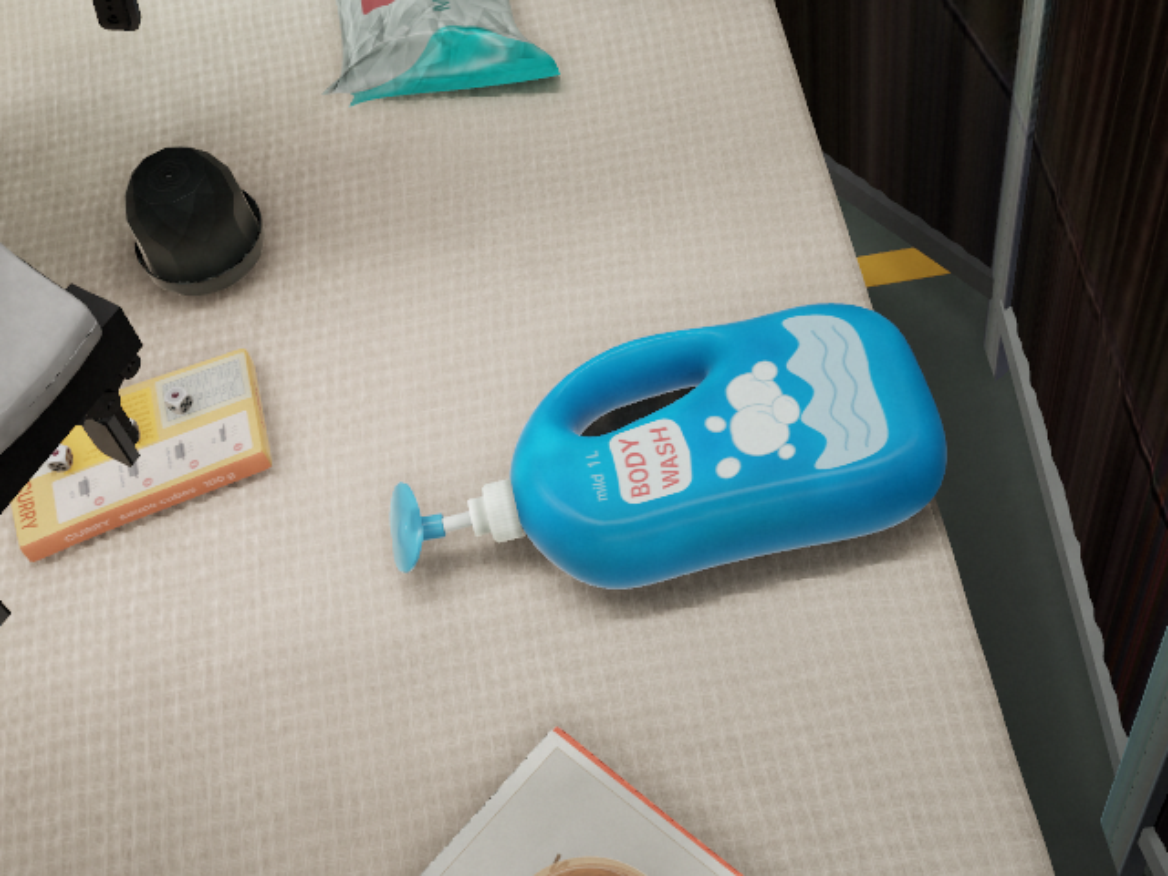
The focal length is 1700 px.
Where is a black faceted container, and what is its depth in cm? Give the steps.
Pixel: (176, 241)
Opposite edges: (156, 151), (218, 275)
Span in the image = sqrt((218 - 156)^2 + (275 - 151)^2) = 139 px
Physical span: about 8.2 cm
Depth = focal length * physical span / span in the image = 1700 * 8.2 / 139 = 100.3 cm
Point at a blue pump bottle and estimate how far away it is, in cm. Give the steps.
Pixel: (825, 455)
Opposite edges: (512, 491), (932, 395)
Span in the image = sqrt((932 - 512)^2 + (491 - 395)^2) = 431 px
Physical span: about 22.4 cm
Depth = focal length * physical span / span in the image = 1700 * 22.4 / 431 = 88.4 cm
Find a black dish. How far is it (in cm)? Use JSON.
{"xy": [212, 287], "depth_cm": 104.8}
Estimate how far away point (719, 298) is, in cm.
100.9
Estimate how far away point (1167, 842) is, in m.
1.404
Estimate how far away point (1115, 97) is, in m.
1.236
